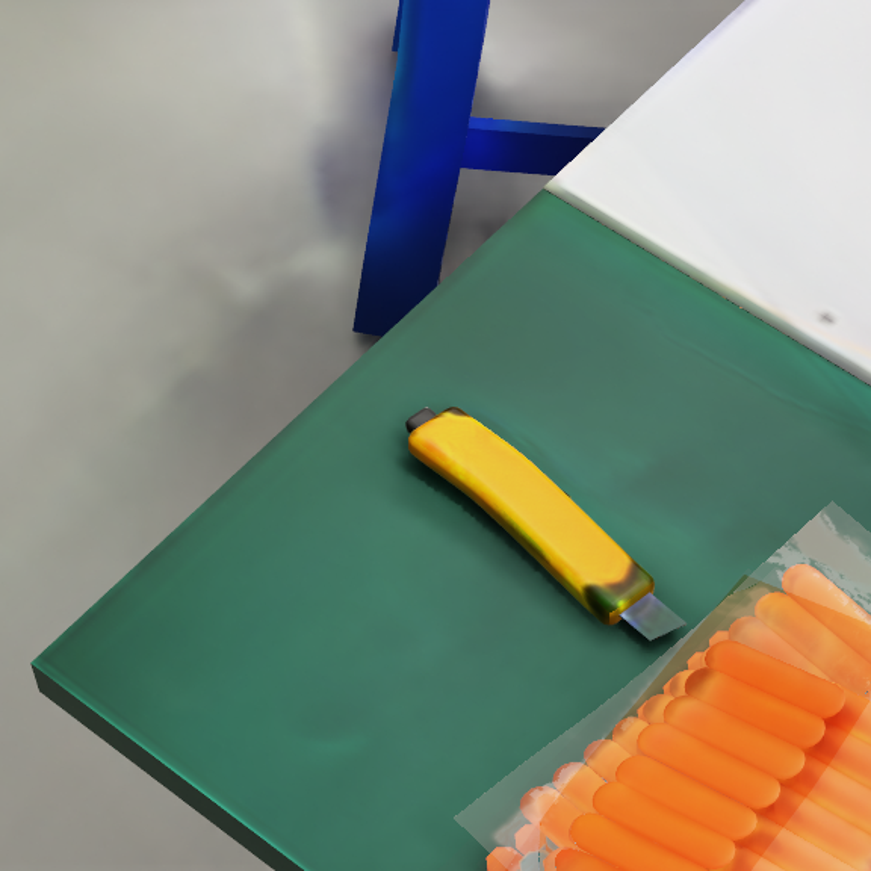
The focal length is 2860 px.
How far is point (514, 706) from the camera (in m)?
1.177
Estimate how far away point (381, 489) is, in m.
1.245
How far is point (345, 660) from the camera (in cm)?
119.2
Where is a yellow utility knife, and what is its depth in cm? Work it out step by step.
Pixel: (557, 526)
Edges: (419, 411), (668, 633)
Size in the image = sqrt((668 - 419)^2 + (633 - 411)^2) = 334 px
Physical size: about 15.0 cm
Depth = focal length * physical size / size in the image = 2860 * 15.0 / 334 = 128.4 cm
